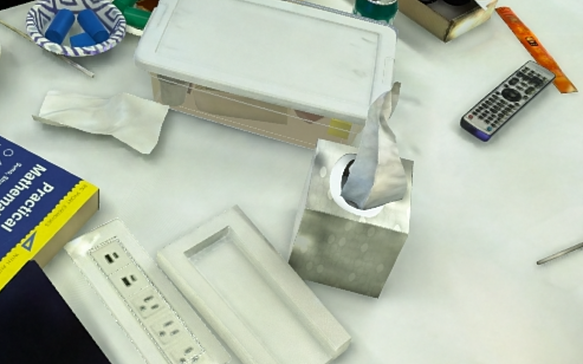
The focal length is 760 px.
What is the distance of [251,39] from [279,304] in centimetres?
35.7

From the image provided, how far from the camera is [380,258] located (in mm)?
863

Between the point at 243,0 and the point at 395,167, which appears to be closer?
the point at 395,167

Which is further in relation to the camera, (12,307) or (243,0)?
(243,0)

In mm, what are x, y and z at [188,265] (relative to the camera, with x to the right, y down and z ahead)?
(-119, 96, 870)

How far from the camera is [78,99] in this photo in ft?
3.399

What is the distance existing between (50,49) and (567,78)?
2.659 ft

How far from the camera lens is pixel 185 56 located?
960mm

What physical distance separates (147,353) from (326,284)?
229 mm

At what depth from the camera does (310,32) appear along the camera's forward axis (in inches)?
41.01

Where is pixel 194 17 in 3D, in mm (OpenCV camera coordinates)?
(-132, -226, 1016)

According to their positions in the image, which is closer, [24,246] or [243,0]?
[24,246]

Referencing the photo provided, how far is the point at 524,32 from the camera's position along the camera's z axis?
132.0 cm

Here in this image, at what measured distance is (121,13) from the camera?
113.4 centimetres

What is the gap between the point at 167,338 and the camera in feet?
2.737

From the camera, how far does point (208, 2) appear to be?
1043 mm

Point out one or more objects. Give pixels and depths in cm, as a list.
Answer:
- black remote control (519, 89): 118.8 cm
- white paper napkin (141, 119): 101.4 cm
- silver tissue box (326, 251): 87.1 cm
- white power strip (137, 280): 87.4 cm

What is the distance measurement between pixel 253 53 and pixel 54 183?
309 millimetres
